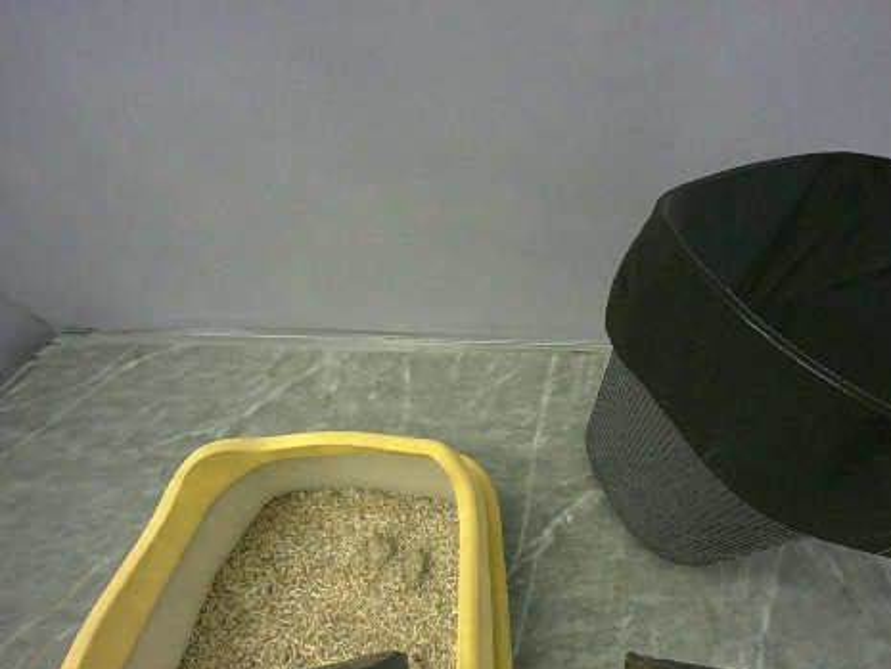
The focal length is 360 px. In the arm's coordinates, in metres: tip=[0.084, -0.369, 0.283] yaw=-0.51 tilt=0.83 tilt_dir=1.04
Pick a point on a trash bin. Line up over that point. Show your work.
Trash bin: at (679, 522)
Going straight down, the gripper lands at: (490, 655)
Gap right in the image ≈ 0.161 m
Gap up in the image ≈ 0.089 m
Image right, in the arm's axes = (cos(yaw), sin(yaw)) = (cos(-0.51), sin(-0.51)) = (0.873, -0.488)
Image up, in the arm's axes = (-sin(yaw), cos(yaw)) = (0.488, 0.873)
Move = gap right * image right + gap up * image up = 0.161 * (0.873, -0.488) + 0.089 * (0.488, 0.873) = (0.184, -0.001) m
New position = tip + move = (0.084, -0.369) + (0.184, -0.001) = (0.268, -0.370) m
Length of the move = sqrt(0.184^2 + (-0.001)^2) = 0.184 m
Lined up already (within 0.02 m)? 0.184 >= 0.02, so no
